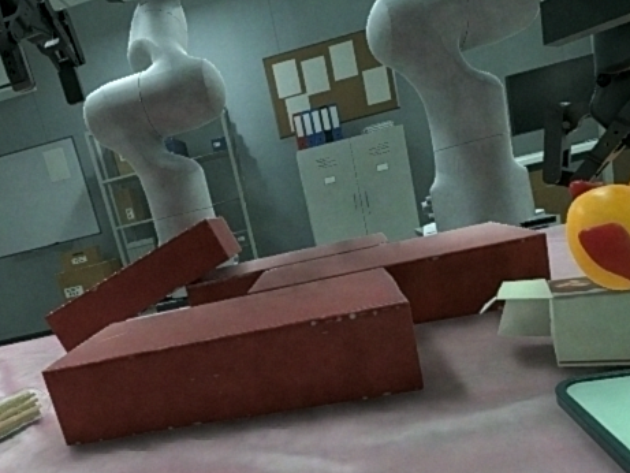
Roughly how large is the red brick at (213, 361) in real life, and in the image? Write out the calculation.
Actual size ≈ 22.9 cm
Opposite edges: (48, 391), (413, 326)
Size in the image = √((413 - 48)² + (391 - 326)²) = 371 px
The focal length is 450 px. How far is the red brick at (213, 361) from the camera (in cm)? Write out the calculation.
Depth = focal length · actual size / size in the image = 450 · 22.9 / 371 = 27.8 cm
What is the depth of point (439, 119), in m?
0.691
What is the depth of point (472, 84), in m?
0.651
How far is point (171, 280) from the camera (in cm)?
51.7
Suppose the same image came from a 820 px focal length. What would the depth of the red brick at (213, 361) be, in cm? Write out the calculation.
Depth = focal length · actual size / size in the image = 820 · 22.9 / 371 = 50.6 cm
